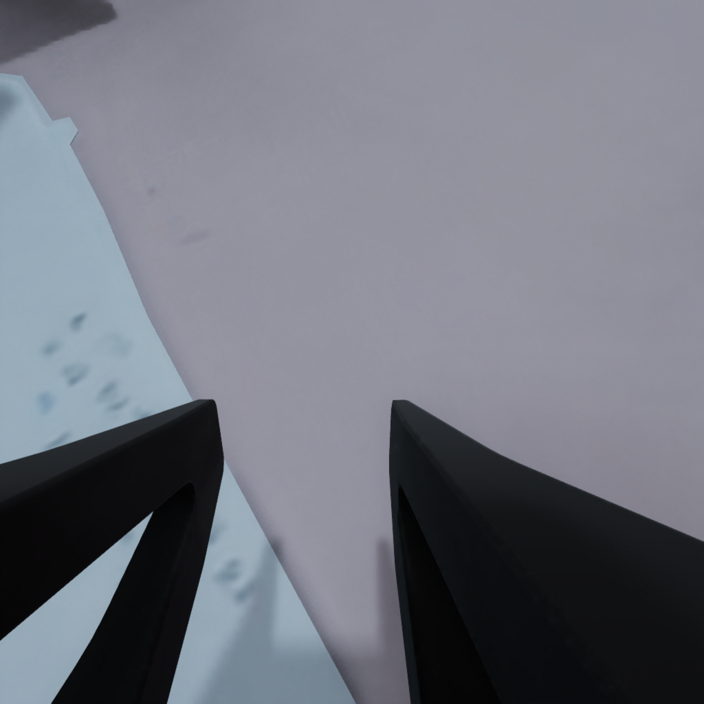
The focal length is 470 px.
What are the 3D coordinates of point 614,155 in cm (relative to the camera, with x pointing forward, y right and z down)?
(20.3, 11.4, -8.6)

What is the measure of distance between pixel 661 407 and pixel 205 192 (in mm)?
196

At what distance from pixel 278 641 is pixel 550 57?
0.267 m

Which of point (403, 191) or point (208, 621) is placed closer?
point (208, 621)

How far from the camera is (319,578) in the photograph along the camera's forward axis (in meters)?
0.150

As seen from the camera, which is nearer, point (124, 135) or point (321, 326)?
point (321, 326)

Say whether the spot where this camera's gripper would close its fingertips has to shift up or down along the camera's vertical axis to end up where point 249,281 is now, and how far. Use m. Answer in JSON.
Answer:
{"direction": "up", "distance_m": 0.042}

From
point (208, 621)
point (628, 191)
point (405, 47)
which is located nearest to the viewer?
point (208, 621)

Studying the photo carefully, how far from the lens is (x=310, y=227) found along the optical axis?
19.3 centimetres

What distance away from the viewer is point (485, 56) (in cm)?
22.3

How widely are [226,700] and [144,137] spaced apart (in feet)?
0.710

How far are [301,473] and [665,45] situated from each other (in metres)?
0.260

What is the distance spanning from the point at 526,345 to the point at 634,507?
0.212 feet

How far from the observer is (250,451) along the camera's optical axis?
163 mm

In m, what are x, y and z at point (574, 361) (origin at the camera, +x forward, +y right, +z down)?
(0.173, 0.082, 0.004)

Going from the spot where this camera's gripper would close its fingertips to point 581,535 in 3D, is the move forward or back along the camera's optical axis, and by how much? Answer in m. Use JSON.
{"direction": "back", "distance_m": 0.053}

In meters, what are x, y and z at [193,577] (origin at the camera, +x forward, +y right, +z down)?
(0.068, -0.023, 0.033)

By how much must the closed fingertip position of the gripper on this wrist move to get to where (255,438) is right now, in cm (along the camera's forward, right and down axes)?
(8.3, -2.6, 1.6)

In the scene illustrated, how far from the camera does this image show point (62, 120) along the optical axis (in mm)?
209

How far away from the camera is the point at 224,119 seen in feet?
0.694

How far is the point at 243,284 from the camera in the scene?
0.184 meters

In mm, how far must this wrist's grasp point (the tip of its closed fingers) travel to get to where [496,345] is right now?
114

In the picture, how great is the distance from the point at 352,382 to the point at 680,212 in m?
0.154

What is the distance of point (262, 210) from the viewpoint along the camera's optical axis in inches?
7.70

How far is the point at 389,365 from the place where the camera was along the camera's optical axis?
0.173 m

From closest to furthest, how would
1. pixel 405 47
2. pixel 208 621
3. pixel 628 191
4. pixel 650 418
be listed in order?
pixel 208 621 → pixel 650 418 → pixel 628 191 → pixel 405 47

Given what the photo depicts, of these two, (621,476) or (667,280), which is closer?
(621,476)
